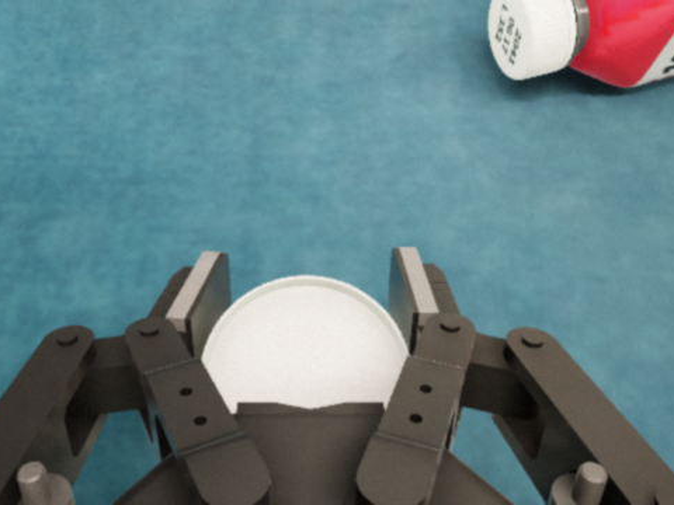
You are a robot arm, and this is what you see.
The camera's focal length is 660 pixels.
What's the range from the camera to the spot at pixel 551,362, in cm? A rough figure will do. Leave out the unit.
15
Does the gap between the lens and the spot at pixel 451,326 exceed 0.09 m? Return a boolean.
True
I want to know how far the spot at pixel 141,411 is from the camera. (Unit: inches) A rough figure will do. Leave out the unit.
6
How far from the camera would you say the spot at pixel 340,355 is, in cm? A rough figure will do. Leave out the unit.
17
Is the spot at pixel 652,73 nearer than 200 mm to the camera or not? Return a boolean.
False
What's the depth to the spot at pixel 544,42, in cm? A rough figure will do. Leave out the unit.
27
